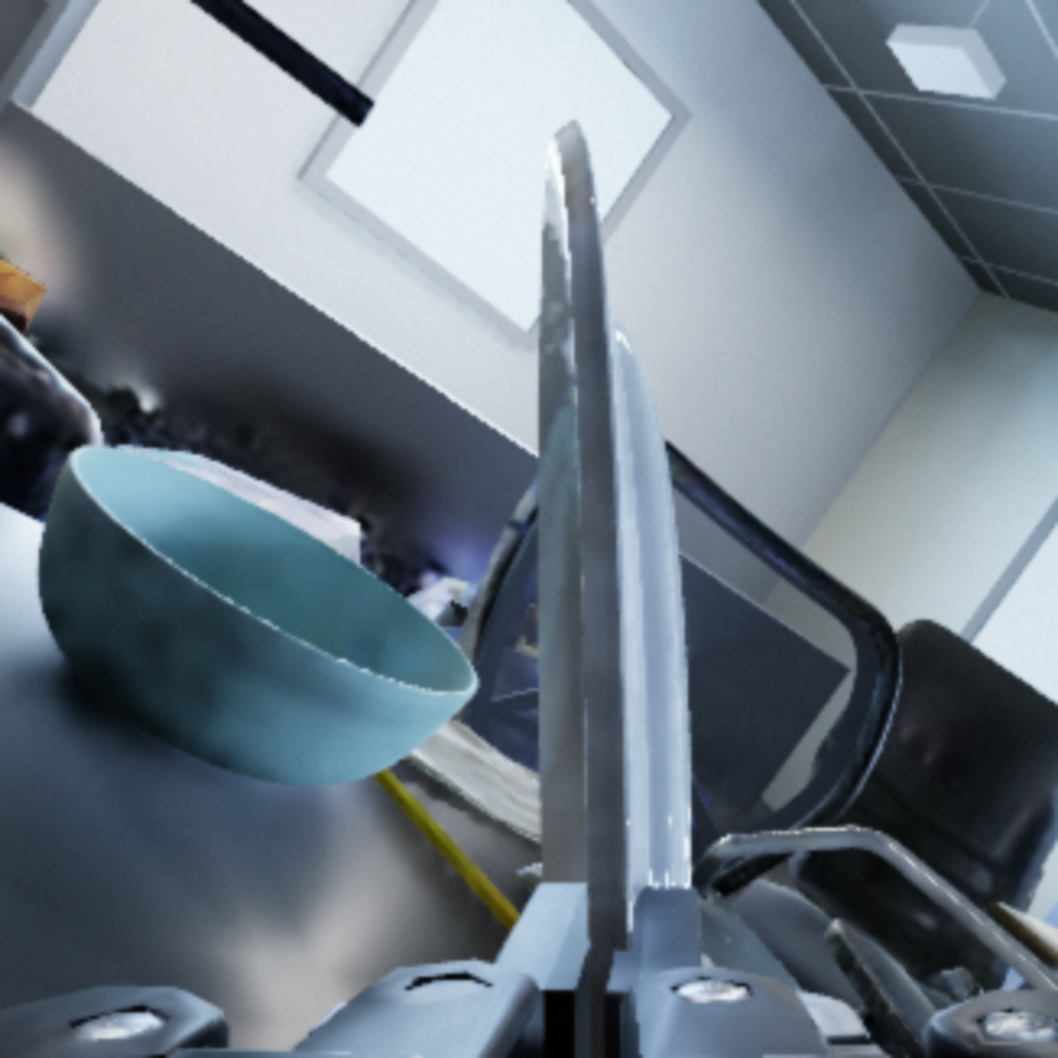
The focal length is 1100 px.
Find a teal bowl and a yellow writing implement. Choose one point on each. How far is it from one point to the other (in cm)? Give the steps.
Teal bowl: at (176, 582), depth ≈ 34.7 cm
Yellow writing implement: at (407, 806), depth ≈ 46.8 cm
Offset across the image ≈ 10.2 cm
Depth offset = 46.8 - 34.7 = 12.1 cm
Total distance = √(offset across the image² + depth offset²) = √(10.2² + 12.1²) = 15.8 cm
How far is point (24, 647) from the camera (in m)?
0.394
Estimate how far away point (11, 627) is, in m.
0.401
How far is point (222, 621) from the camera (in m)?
0.349
